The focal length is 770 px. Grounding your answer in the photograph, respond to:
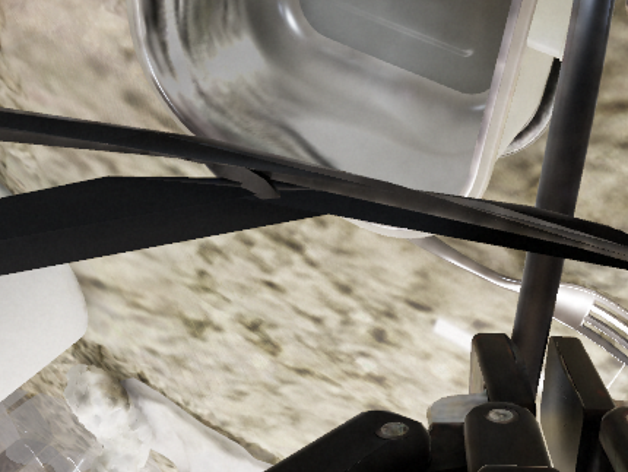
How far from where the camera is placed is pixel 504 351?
5.97 inches

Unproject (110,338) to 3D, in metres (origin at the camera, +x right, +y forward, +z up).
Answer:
(-0.132, 0.527, -0.069)

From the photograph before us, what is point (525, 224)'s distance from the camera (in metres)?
0.065

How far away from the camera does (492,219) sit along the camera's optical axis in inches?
2.55

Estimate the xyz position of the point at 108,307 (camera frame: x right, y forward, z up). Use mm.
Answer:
(-127, 505, -47)

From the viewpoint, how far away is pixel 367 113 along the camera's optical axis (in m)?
0.260

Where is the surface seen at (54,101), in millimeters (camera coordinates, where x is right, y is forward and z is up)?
(-128, 418, 66)

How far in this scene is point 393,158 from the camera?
0.805 ft

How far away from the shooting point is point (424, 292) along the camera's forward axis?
1.095 ft

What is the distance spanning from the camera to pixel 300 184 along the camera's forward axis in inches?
2.42

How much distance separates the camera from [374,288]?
1.152 ft

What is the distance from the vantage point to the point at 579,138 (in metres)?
0.135
